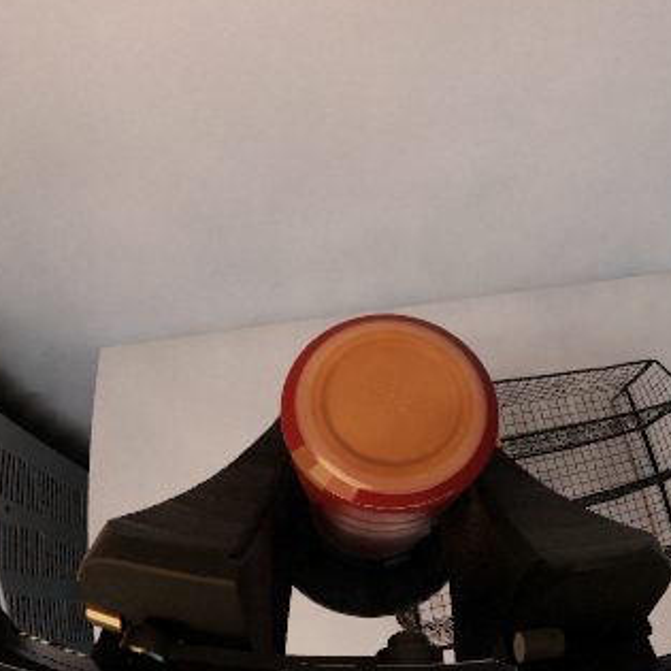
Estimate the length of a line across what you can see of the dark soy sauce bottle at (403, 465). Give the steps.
Real span ≈ 2.5 cm
Endpoints: (294, 465), (485, 465)
Span in the image = 485 - 294 = 191 px
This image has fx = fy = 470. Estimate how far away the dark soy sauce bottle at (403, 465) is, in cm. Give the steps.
Depth = focal length · real span / span in the image = 470 · 2.5 / 191 = 6.2 cm
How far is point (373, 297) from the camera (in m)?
0.637
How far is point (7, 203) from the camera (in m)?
0.356
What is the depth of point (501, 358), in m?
0.637
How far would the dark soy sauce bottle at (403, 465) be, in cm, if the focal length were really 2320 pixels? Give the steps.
Depth = focal length · real span / span in the image = 2320 · 2.5 / 191 = 30.4 cm
